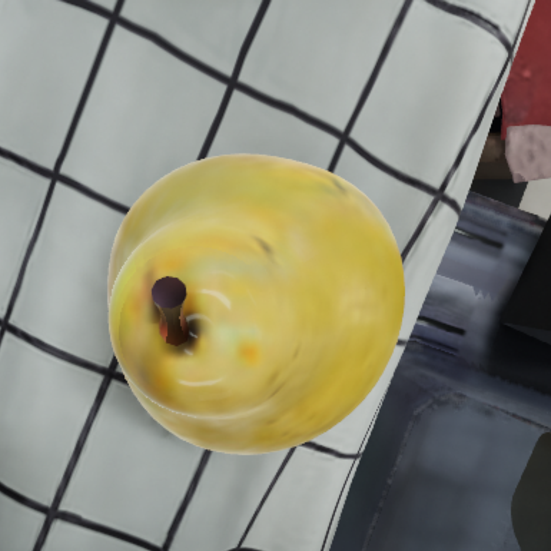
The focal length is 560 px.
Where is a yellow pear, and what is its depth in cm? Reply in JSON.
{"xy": [298, 275], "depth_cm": 9.7}
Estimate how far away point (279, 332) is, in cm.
8.9
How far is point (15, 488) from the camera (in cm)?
17.6
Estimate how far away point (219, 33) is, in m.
0.163
